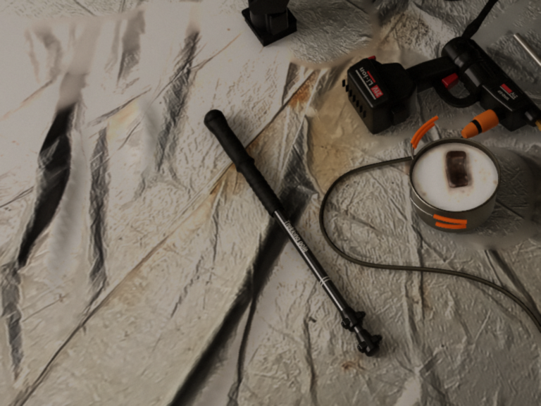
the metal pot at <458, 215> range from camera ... 2.21 m
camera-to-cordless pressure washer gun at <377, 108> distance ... 2.30 m
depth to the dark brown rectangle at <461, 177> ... 2.23 m
